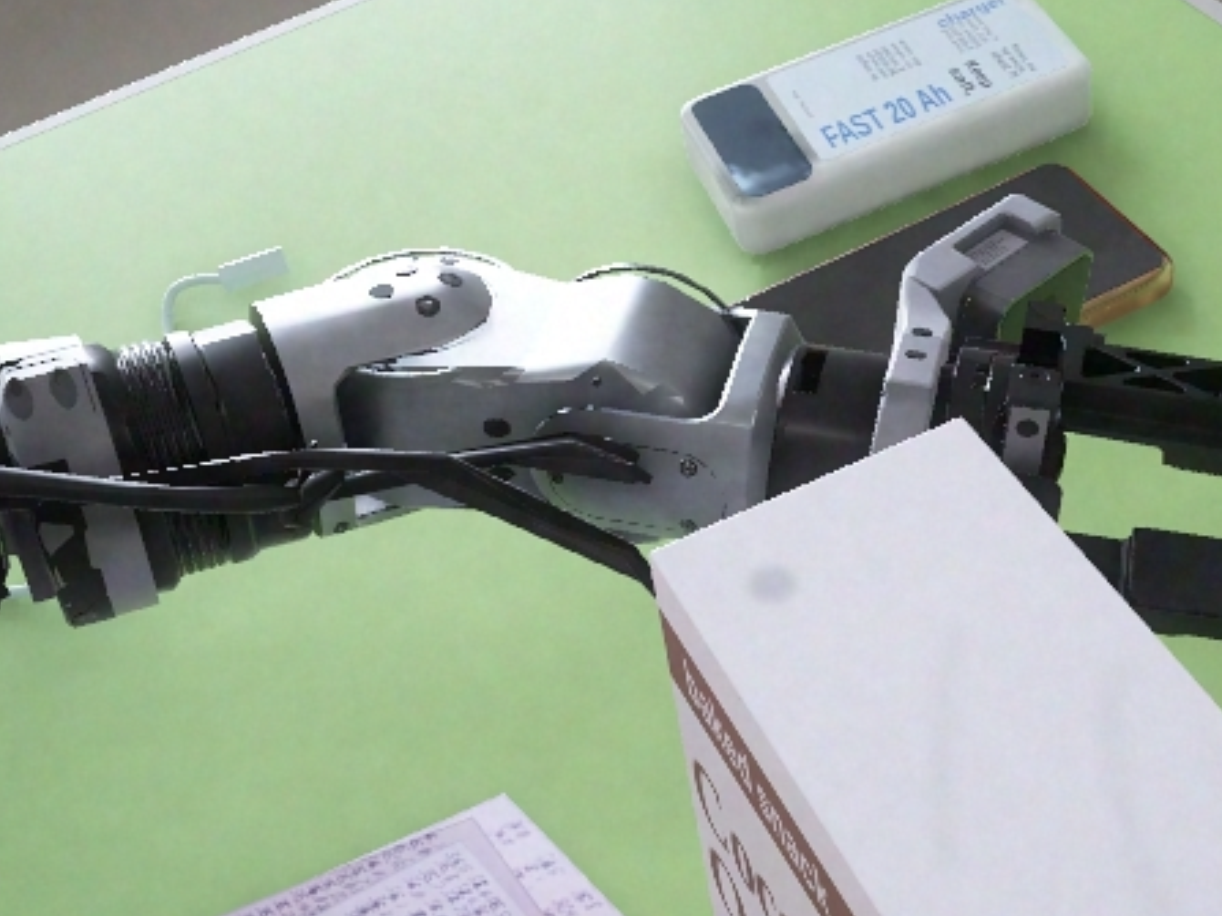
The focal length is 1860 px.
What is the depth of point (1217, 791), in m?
0.301
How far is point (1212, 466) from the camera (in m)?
0.417
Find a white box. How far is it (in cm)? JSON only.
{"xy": [930, 739], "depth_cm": 31.4}
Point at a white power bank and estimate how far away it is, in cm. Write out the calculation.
Pixel: (843, 113)
Endpoints: (704, 185), (1073, 43)
Size in pixels = √((1073 - 704)² + (185 - 43)²) = 395 px
True size ≈ 14.9 cm
Depth = focal length × true size / size in pixels = 1860 × 14.9 / 395 = 70.2 cm
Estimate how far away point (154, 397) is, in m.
0.422
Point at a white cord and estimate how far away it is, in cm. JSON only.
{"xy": [272, 258], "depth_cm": 68.9}
